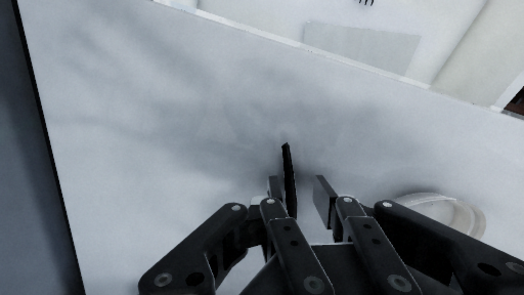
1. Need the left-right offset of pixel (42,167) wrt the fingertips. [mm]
left 187mm
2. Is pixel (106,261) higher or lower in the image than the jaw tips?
lower
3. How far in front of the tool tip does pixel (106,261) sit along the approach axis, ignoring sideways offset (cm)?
4.0cm
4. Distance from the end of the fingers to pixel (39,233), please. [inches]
8.2in
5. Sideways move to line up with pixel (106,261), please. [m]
left 0.179m
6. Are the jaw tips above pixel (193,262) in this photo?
yes
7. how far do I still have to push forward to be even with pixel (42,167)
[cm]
1.0cm
